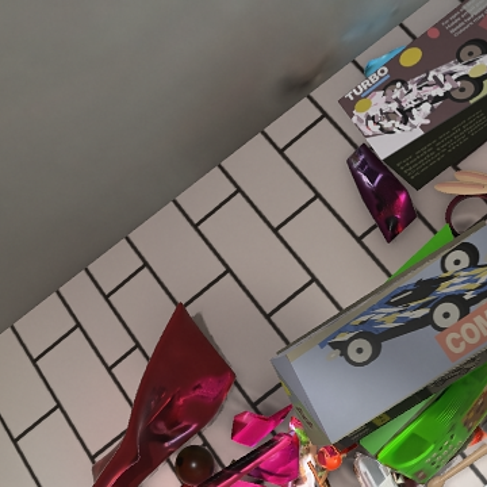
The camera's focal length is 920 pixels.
Let me check the distance from the purple plastic toy located at (378, 192) to the toy kit box located at (299, 405).
A) 21.3 in B) 6.9 in C) 37.3 in D) 12.2 in
D
Estimate the physical length of the purple plastic toy located at (378, 192) from the picture.
A) 9.0 in B) 4.5 in
B
What gripper opening do I need for the purple plastic toy located at (378, 192)?
A) 3.2 in B) 5.2 in C) 1.9 in
C
Could you check which is nearer to the camera, the toy kit box located at (299, 405) or the purple plastic toy located at (378, 192)?
A) the toy kit box B) the purple plastic toy
A
